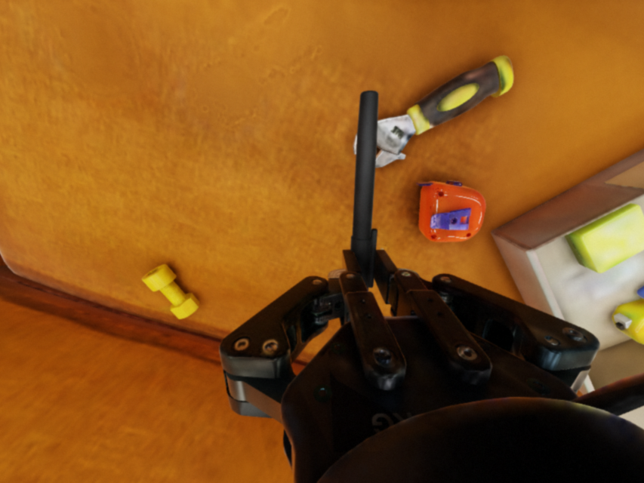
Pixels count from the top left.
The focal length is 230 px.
[request] depth of the adjustable wrench located at column 438, row 113
[reply] 0.192 m.
[request] Depth to pixel column 101, row 468, please.
[reply] 0.202 m.
[request] How far is it from pixel column 233, row 269 over to the yellow tape measure located at column 639, row 314?
[reply] 0.459 m.
[request] I'm wondering how far the black marker located at column 366, row 159 is from the orange-red tape measure located at column 437, row 217.
[reply] 0.110 m.
[request] Say which is nearer to the lens: the black marker located at column 366, row 159 or the orange-red tape measure located at column 437, row 217.
[reply] The black marker.
